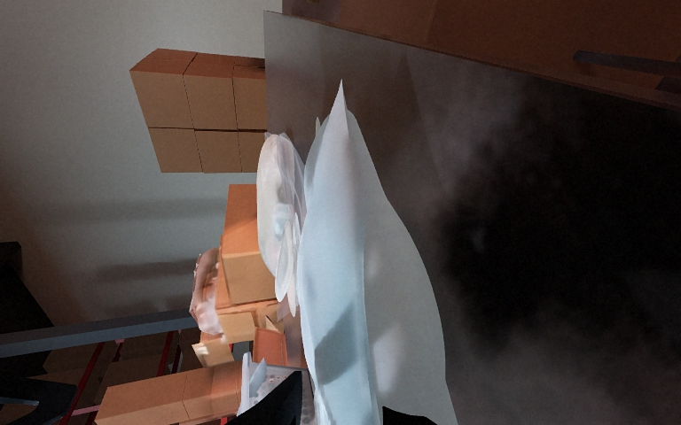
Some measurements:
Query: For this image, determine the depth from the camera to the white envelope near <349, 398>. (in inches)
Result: 3.0 inches
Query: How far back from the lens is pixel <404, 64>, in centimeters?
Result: 12.9 centimeters
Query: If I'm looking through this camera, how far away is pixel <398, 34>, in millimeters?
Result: 486 millimeters
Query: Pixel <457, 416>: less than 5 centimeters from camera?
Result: Nope
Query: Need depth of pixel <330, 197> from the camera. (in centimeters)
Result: 10.4 centimeters
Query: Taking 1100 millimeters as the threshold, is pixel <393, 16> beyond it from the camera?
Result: Nope
